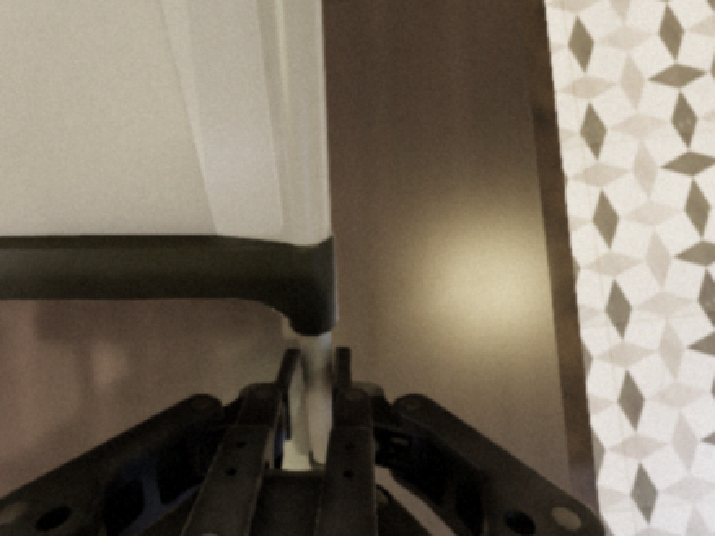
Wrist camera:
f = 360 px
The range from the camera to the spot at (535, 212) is 237 mm.
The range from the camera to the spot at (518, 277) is 233 mm.
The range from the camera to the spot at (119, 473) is 86 mm.
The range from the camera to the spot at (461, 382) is 227 mm.
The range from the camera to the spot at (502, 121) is 241 mm.
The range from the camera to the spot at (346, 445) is 88 mm.
